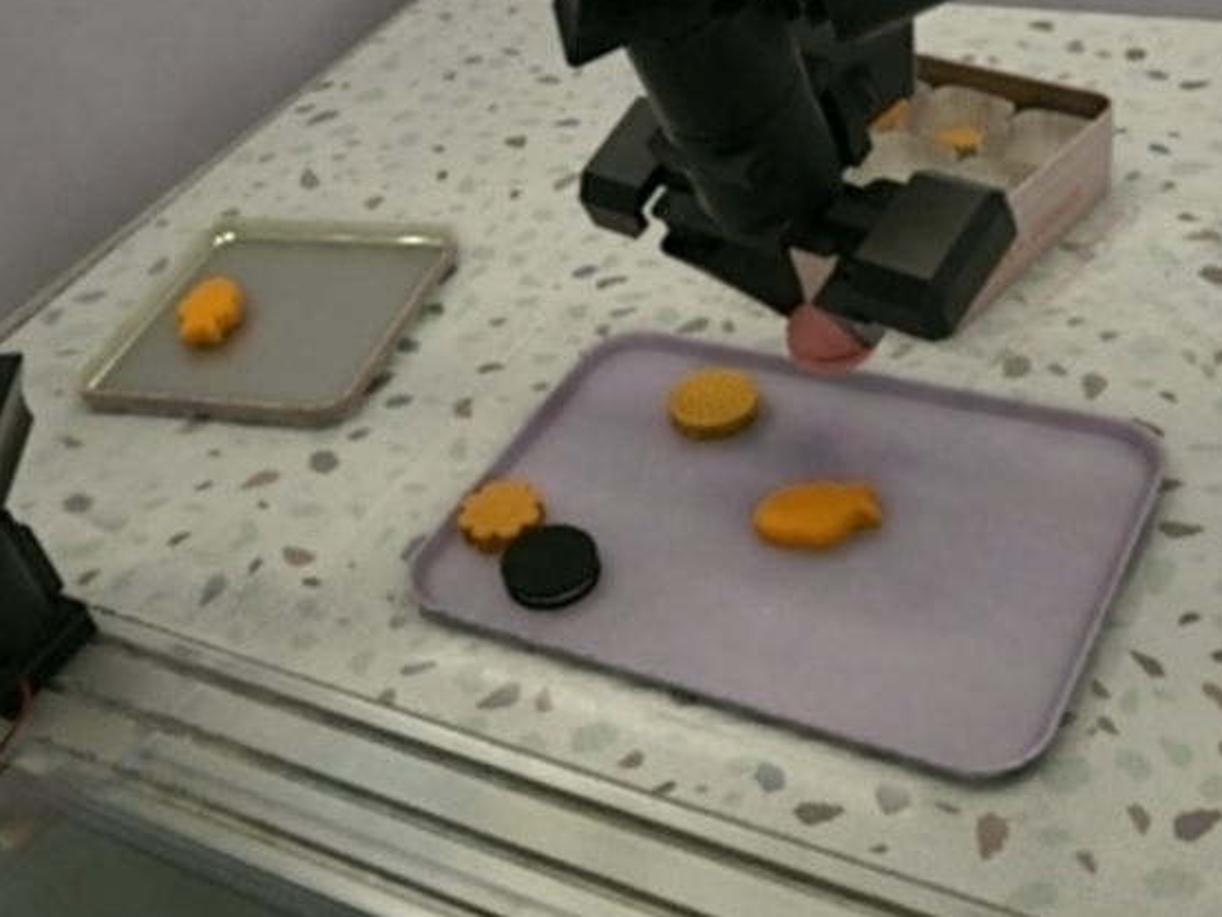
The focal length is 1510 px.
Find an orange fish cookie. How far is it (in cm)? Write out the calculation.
Location: (807, 520)
Edges: (753, 527), (877, 507)
Apparent span = √((877 − 753)² + (527 − 507)²) = 126 px
Actual span ≈ 5.6 cm
Depth = focal length × actual span ÷ apparent span = 1510 × 5.6 ÷ 126 = 67.1 cm
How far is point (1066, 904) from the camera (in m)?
0.535
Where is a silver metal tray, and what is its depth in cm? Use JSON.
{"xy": [310, 290], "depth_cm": 91.9}
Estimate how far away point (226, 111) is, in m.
1.133
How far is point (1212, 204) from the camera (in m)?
0.832
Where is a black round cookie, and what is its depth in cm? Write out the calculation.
Location: (540, 566)
Edges: (503, 583), (598, 551)
Apparent span = √((598 − 503)² + (583 − 551)²) = 100 px
Actual span ≈ 4.5 cm
Depth = focal length × actual span ÷ apparent span = 1510 × 4.5 ÷ 100 = 68.0 cm
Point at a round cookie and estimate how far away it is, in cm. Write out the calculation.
Location: (714, 403)
Edges: (667, 405), (760, 405)
Apparent span = 760 − 667 = 93 px
Actual span ≈ 4.6 cm
Depth = focal length × actual span ÷ apparent span = 1510 × 4.6 ÷ 93 = 74.7 cm
